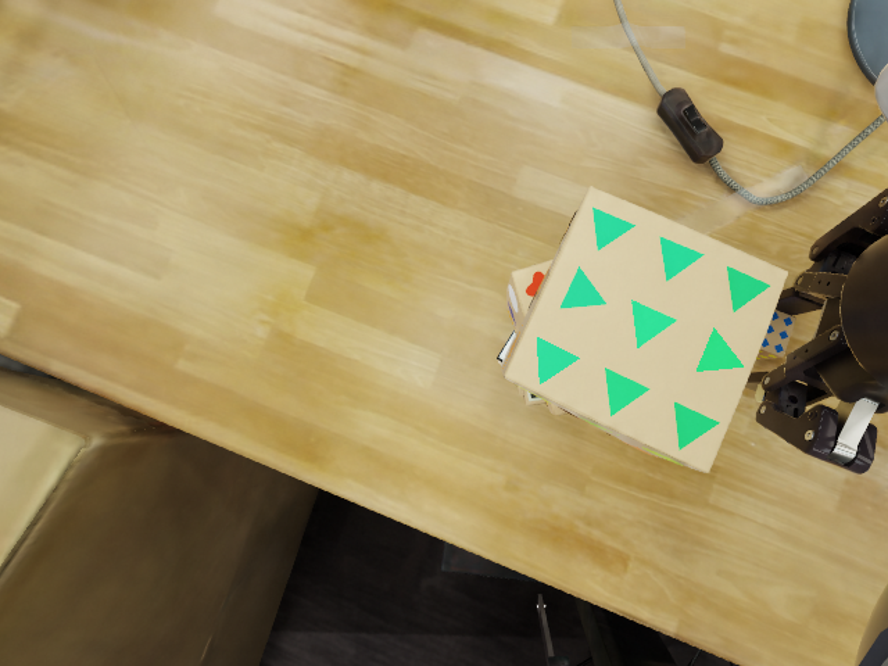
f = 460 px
Prompt: Edge to edge, how wide is the puzzle cube at (644, 371)?
(A) 5.6 centimeters (B) 1.9 centimeters (C) 9.7 centimeters (D) 3.3 centimeters
Response: (A)

Prompt: Does the black switch at (676, 120) or the puzzle cube at (644, 371) sit farther from the camera?
(A) the puzzle cube (B) the black switch
Response: (B)

Prompt: How far off is the lamp cord at (824, 171) from whoever took this picture?
(A) 51.8 centimeters (B) 33.5 centimeters
Response: (B)

